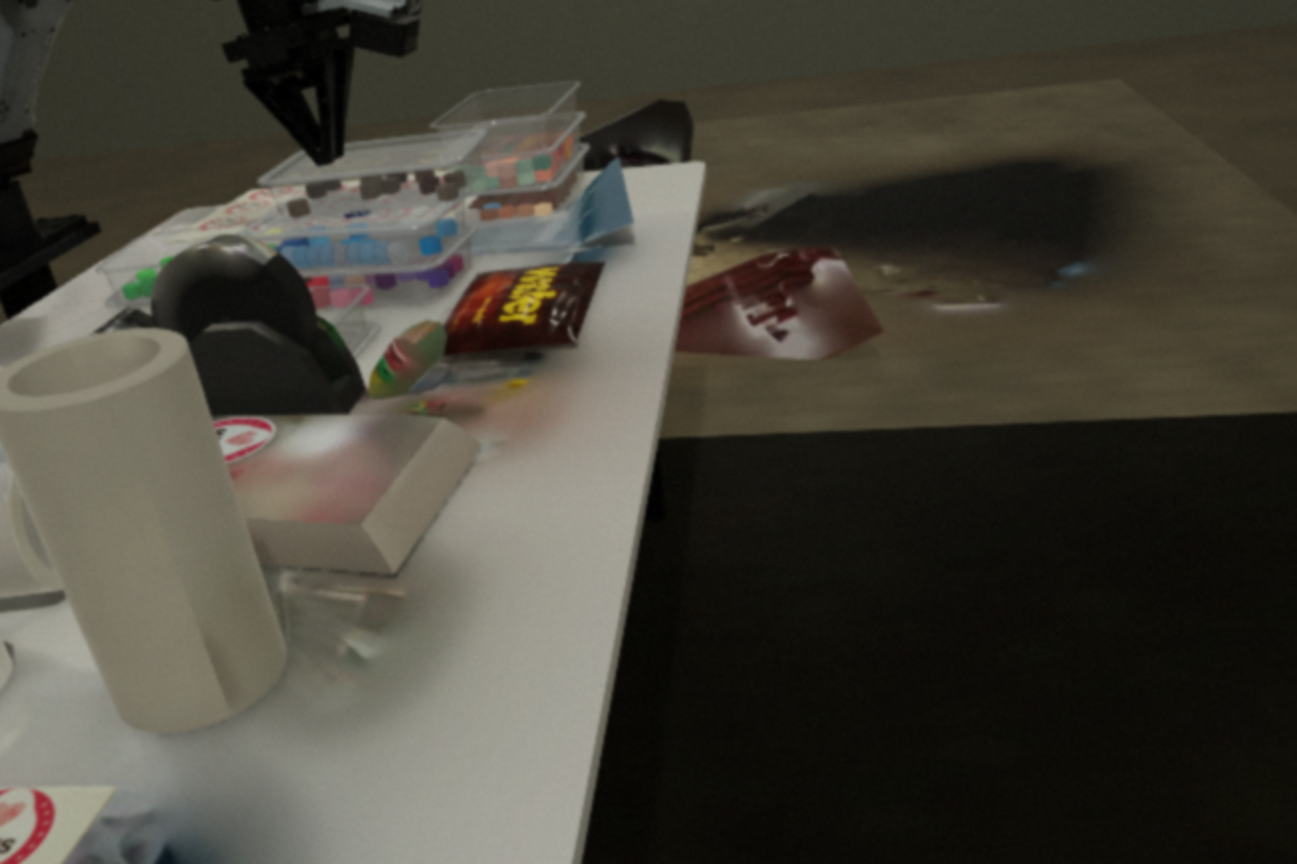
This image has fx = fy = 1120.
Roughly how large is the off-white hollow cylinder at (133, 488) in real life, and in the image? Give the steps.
True span ≈ 16.6 cm
Endpoints: (70, 339), (231, 716)
Span in the image = √((231 − 70)² + (716 − 339)²) = 410 px
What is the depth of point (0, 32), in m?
0.977
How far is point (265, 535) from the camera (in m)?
0.566
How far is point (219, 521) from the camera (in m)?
0.443
